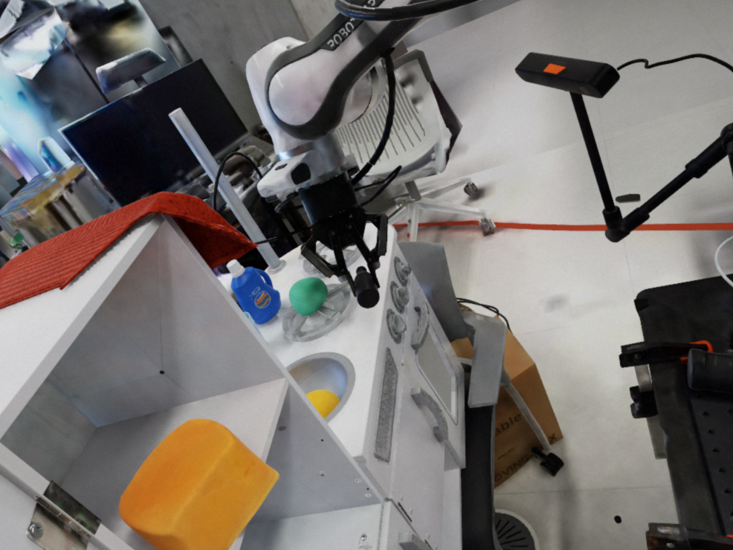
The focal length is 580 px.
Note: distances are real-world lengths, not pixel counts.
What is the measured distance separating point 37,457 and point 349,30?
1.860ft

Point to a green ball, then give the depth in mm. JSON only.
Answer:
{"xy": [308, 298], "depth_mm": 932}

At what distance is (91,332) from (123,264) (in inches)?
8.03

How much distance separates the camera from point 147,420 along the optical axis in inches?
26.51

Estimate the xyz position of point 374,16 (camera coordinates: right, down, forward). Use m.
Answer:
(0.007, -0.228, 0.512)

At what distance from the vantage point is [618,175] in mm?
2473

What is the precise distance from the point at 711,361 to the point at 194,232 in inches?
24.00

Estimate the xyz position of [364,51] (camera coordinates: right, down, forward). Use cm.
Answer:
(-0.2, -22.9, 59.6)

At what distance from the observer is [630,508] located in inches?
54.78

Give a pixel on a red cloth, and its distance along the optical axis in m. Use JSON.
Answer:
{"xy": [23, 270], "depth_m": 0.527}

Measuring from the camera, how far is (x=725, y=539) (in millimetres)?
552

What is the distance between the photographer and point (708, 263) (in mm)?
1878

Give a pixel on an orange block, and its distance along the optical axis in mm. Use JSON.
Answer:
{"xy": [218, 487], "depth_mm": 463}

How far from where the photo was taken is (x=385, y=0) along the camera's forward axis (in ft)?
1.884

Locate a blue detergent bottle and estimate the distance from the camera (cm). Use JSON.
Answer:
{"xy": [266, 304], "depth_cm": 102.2}

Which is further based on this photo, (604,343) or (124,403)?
(604,343)

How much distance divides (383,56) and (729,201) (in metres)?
1.929

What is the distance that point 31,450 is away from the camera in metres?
0.629

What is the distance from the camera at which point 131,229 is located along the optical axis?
1.632 feet

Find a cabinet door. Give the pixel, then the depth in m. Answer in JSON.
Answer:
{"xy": [427, 463], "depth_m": 0.901}

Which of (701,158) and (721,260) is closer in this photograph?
(701,158)

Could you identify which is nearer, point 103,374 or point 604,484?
point 103,374
